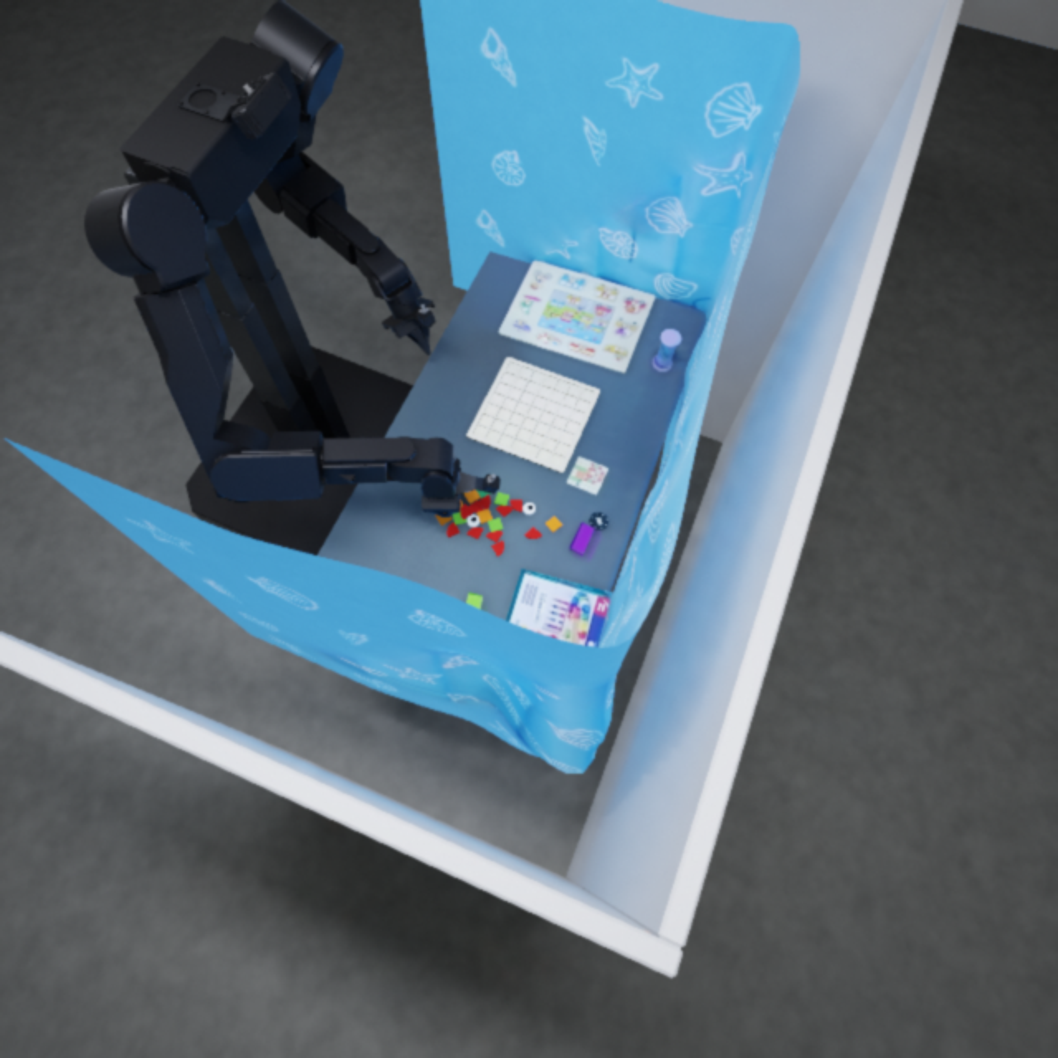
Give your best guess for how wide the white grid board at x=531, y=417 is. I need it in metres. Tell me briefly. Answer: 0.22 m wide.
what's the real distance the white grid board at x=531, y=417 to the puzzle board at x=586, y=321
I need it in metres. Answer in a sentence. Answer: They're about 0.28 m apart.
